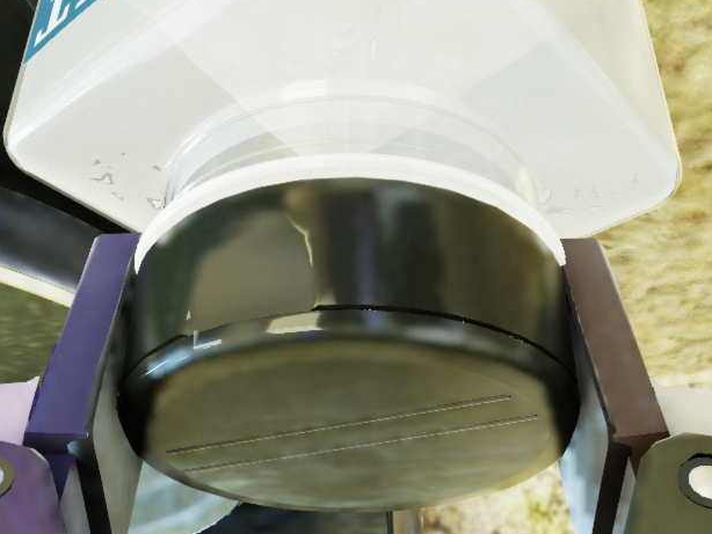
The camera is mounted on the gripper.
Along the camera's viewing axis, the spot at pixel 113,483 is 10.7 cm out.
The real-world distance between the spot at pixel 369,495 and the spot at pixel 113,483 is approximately 3.8 cm.
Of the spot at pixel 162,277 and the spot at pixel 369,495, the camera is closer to the spot at pixel 162,277.
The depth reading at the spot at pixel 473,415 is 10.9 cm.
